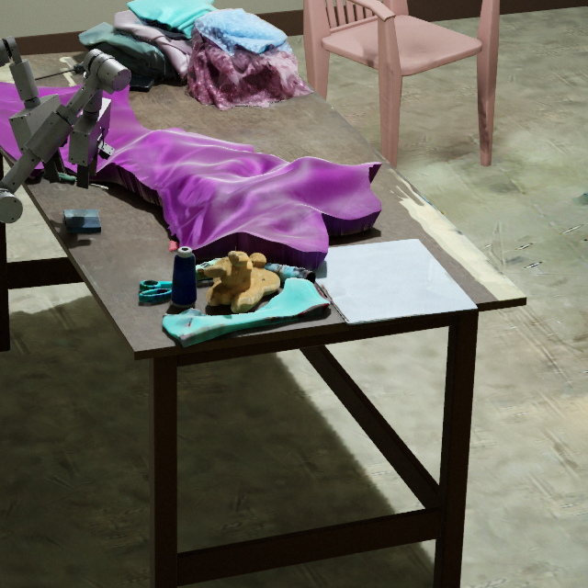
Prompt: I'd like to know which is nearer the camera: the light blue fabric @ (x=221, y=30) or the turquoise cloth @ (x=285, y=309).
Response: turquoise cloth

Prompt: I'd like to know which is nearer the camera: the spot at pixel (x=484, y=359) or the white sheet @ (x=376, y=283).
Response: white sheet @ (x=376, y=283)

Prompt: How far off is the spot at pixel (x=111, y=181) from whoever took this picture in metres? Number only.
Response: 5.01

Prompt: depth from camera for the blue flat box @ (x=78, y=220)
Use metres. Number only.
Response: 4.78

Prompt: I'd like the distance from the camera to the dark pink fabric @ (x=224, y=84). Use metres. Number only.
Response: 5.47

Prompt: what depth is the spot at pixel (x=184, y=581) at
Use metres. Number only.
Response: 4.64

